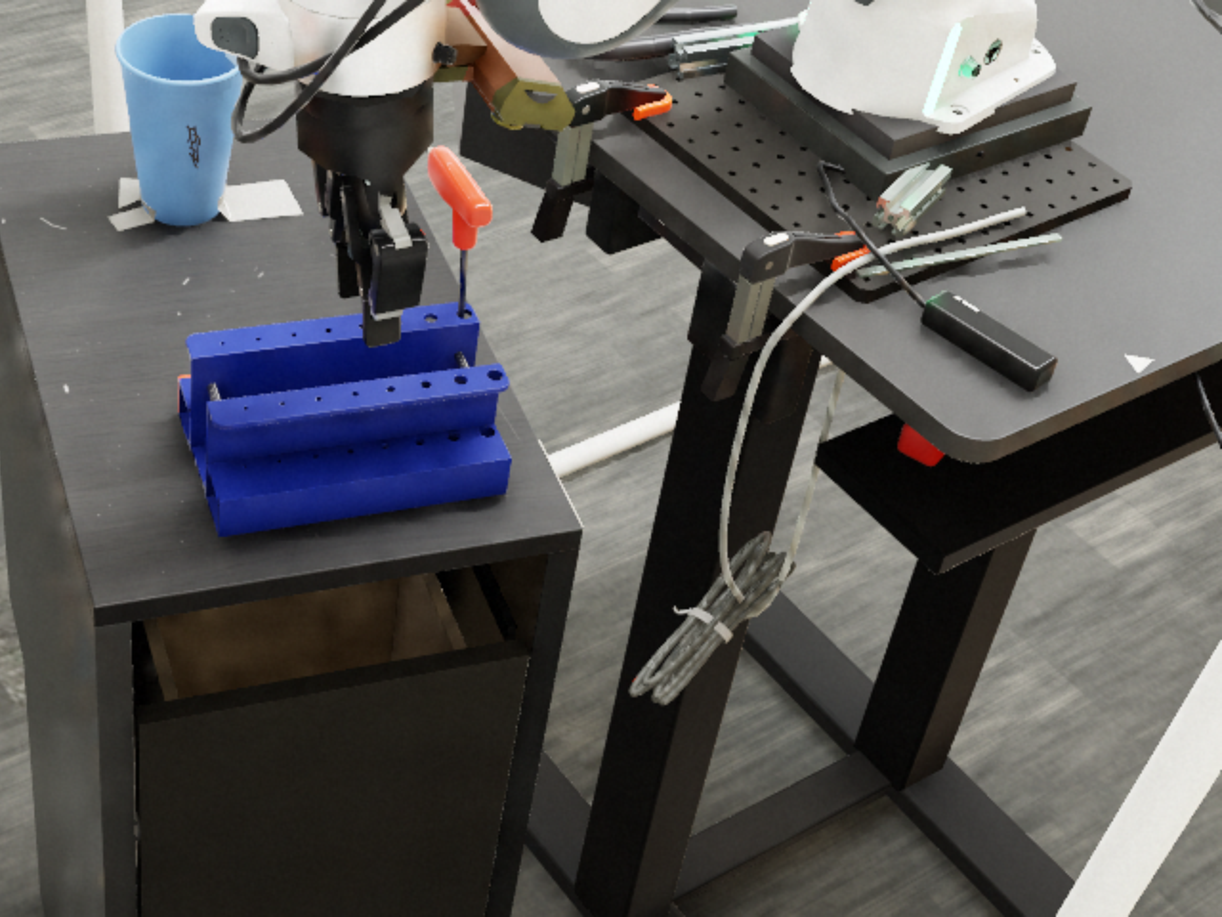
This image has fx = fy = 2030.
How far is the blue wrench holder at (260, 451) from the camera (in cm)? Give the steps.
Actual size ~ 20.8 cm
Edges: (187, 438), (505, 390)
Size in the image = sqrt((505 - 187)**2 + (438 - 390)**2) = 322 px
Distance = focal length * actual size / size in the image = 2030 * 20.8 / 322 = 131.1 cm
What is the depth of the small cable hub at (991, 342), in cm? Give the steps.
Actual size ~ 10.4 cm
Edges: (926, 302), (1049, 379)
Size in the image = sqrt((1049 - 926)**2 + (379 - 302)**2) = 145 px
Distance = focal length * actual size / size in the image = 2030 * 10.4 / 145 = 145.6 cm
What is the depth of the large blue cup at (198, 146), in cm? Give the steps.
Actual size ~ 14.9 cm
Edges: (186, 13), (205, 221)
Size in the image = sqrt((205 - 186)**2 + (221 - 13)**2) = 209 px
Distance = focal length * actual size / size in the image = 2030 * 14.9 / 209 = 144.7 cm
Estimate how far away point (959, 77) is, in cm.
158.6
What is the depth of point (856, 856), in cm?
232.7
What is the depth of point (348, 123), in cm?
107.1
